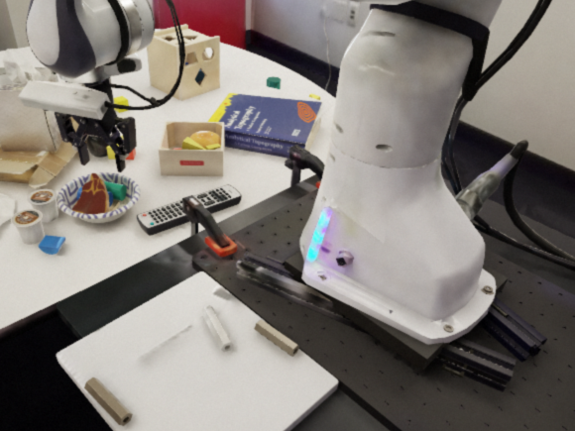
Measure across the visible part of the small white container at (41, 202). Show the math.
Real size ≈ 6.0 cm
Edges: (40, 189), (44, 221)
Apparent size = √((44 - 40)² + (221 - 189)²) = 32 px
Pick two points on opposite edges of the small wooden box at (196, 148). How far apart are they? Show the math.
Real size ≈ 13.3 cm
Edges: (158, 148), (223, 148)
Apparent size = 223 - 158 = 65 px
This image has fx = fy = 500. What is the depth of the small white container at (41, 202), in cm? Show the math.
Distance from the camera = focal length × real size / apparent size = 500 × 6.0 / 32 = 93.8 cm
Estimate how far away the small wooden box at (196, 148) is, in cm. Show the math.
Distance from the camera = focal length × real size / apparent size = 500 × 13.3 / 65 = 102.3 cm
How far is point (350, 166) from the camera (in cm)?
48.4
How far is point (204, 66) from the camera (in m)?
1.349
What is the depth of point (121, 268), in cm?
84.2
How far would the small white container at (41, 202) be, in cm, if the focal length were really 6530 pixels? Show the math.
Distance from the camera = focal length × real size / apparent size = 6530 × 6.0 / 32 = 1224.4 cm
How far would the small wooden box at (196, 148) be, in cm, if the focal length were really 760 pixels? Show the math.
Distance from the camera = focal length × real size / apparent size = 760 × 13.3 / 65 = 155.5 cm
